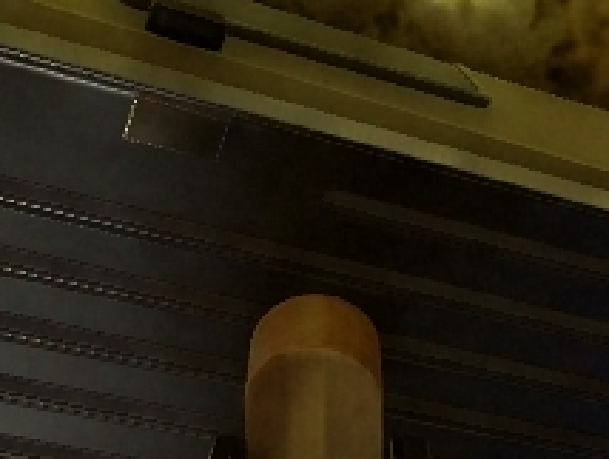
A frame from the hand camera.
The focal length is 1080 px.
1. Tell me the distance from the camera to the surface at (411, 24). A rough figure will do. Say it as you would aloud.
twenty-nine centimetres
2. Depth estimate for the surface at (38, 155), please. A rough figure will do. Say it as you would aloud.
twenty-one centimetres
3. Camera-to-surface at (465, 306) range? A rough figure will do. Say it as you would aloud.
twenty-three centimetres
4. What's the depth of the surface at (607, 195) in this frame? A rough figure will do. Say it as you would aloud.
twenty-three centimetres
